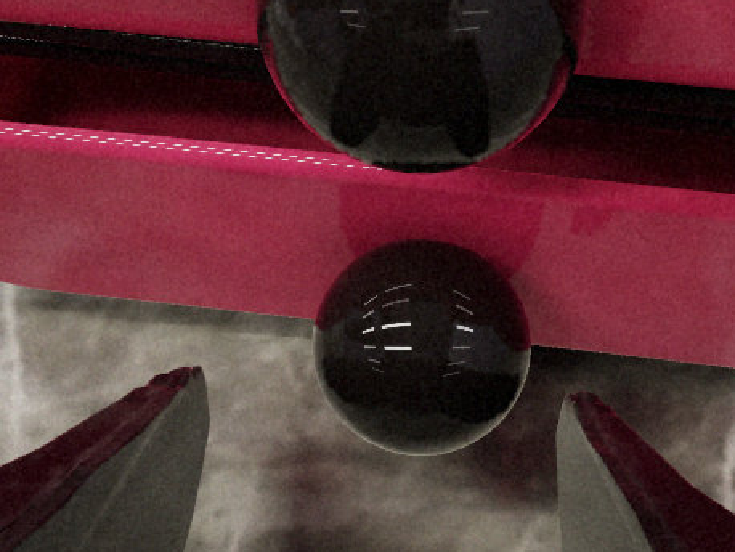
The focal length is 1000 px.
At what distance from the camera does the point at (255,278) appear, in centimetres? A rough figure will do. Answer: 16 cm
Pick the nearer of the point at (686,469) and the point at (97,40). Answer: The point at (97,40)
If I'm looking through this camera, how far away is the point at (347,509), in centimetres? A rough figure will do. Answer: 17 cm
Work out how far the point at (161,445) is from the camera's viewpoint. (in centimetres) A rough figure will do. Answer: 13 cm
What is the distance between the camera and the point at (196,209), in centimetres? A rough figure will do. Answer: 14 cm
In three-dimensional space, how far apart are the point at (97,40) and the point at (196,161), in centimetres? A rough figure will do. Answer: 2 cm
How far back from the lens is the point at (196,161), in centimetres? A rough figure will do. Answer: 13 cm
